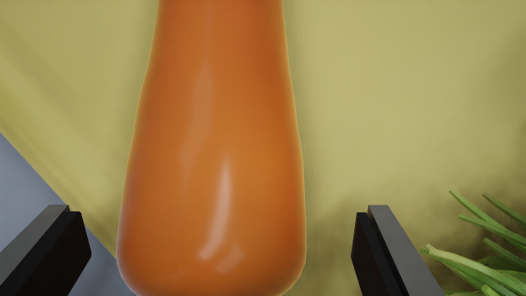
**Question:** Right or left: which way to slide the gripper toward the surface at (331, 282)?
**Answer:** Right.

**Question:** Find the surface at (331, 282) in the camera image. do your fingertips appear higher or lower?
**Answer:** Higher.

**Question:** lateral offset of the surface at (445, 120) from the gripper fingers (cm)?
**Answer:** Right 6.2 cm.

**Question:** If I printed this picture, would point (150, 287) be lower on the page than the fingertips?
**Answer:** Yes.

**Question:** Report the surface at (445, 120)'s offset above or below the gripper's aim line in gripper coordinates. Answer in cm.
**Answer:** Up 1.2 cm.

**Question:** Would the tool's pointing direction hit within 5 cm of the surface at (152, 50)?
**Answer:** Yes.

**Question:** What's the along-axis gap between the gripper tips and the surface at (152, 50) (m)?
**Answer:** About 0.026 m.

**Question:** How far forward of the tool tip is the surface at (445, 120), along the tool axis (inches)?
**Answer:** About 1.4 in.

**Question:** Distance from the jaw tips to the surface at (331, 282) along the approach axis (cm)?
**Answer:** About 1.4 cm.

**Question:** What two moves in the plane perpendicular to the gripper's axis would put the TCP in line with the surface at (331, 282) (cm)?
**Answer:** Right 2.9 cm, down 2.9 cm.

